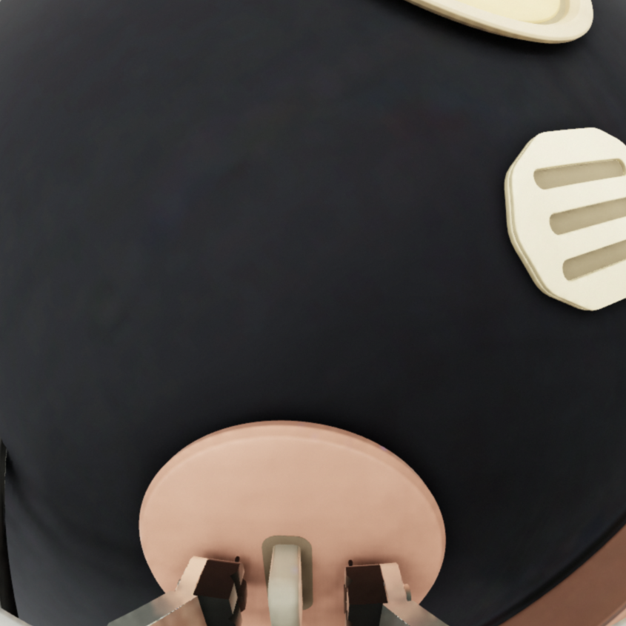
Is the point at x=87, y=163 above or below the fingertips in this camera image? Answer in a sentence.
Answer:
The point at x=87, y=163 appears above the fingertips in the camera image.
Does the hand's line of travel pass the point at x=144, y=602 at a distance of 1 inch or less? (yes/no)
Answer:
no
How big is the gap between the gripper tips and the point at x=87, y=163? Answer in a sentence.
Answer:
Distance from the claw tips to the point at x=87, y=163 is estimated at 5.8 inches.
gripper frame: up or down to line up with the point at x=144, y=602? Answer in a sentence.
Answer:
In the gripper's own frame, the vertical direction toward the point at x=144, y=602 is down.
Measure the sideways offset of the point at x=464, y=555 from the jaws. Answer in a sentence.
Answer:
To line the gripper up with the point at x=464, y=555, it needs to move 2.4 inches to the right.
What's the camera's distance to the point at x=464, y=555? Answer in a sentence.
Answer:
The camera depth at the point at x=464, y=555 is 4.2 inches.
